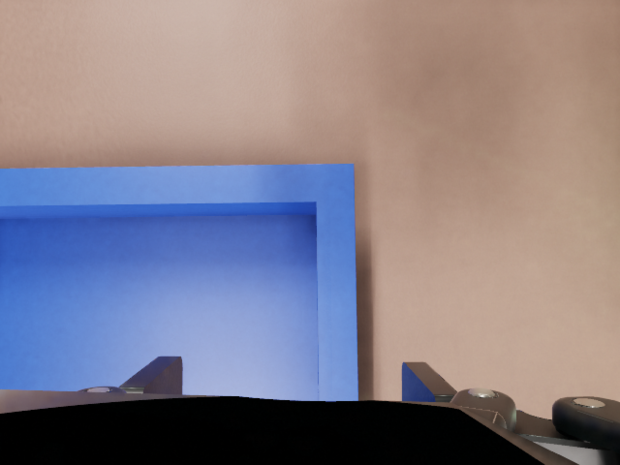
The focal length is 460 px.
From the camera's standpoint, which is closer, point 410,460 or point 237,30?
point 410,460

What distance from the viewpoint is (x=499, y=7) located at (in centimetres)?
34.9

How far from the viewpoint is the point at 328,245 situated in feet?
0.867

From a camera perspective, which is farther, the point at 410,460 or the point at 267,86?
the point at 267,86

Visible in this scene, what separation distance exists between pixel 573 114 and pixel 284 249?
0.772 feet

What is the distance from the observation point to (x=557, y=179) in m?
0.339

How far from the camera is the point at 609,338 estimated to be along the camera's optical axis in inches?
13.01

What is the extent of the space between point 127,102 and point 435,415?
1.219 feet

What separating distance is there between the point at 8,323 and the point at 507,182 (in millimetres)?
373

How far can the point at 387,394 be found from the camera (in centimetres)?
32.9

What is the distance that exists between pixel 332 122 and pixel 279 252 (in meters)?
0.104

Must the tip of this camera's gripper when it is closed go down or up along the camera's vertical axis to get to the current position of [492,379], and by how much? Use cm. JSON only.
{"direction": "down", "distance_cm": 5.4}

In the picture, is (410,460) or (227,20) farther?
(227,20)

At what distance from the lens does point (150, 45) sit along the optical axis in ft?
1.143

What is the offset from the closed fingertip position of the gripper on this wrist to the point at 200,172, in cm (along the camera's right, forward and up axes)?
(-5.9, 12.4, 8.4)

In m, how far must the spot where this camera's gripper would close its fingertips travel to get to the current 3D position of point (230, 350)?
0.194

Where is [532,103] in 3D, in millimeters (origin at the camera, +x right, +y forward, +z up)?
(165, 343, 96)

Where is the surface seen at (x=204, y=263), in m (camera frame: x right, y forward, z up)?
(-0.075, 0.332, -0.023)

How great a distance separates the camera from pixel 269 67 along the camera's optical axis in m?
0.347

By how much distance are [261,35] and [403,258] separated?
197 mm

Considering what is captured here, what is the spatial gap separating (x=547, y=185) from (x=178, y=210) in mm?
262

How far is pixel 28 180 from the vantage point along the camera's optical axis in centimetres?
26.9

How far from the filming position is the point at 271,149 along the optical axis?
342 millimetres

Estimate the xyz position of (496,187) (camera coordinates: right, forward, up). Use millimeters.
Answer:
(136, 339, 33)

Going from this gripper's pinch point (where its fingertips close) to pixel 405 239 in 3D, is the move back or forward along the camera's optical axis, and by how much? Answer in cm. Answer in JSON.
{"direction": "forward", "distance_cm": 19.3}
